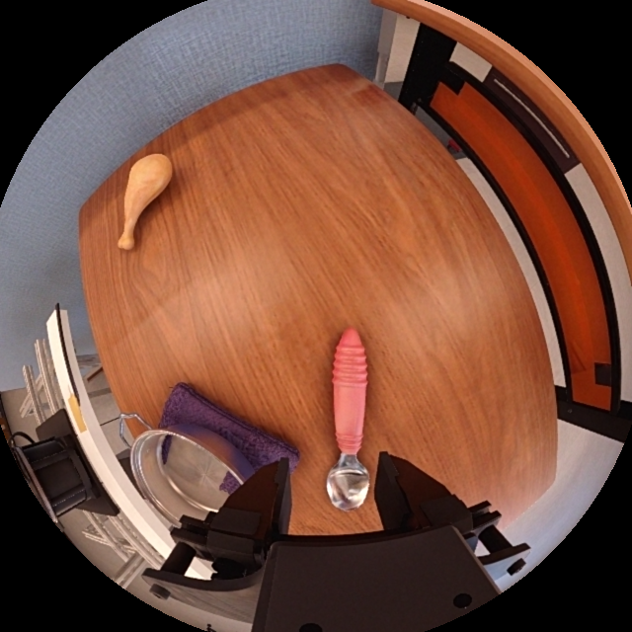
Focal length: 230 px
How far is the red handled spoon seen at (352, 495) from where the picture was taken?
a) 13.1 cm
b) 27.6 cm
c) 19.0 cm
a
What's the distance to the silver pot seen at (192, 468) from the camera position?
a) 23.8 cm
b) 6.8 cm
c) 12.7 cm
c
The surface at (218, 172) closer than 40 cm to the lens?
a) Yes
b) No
a
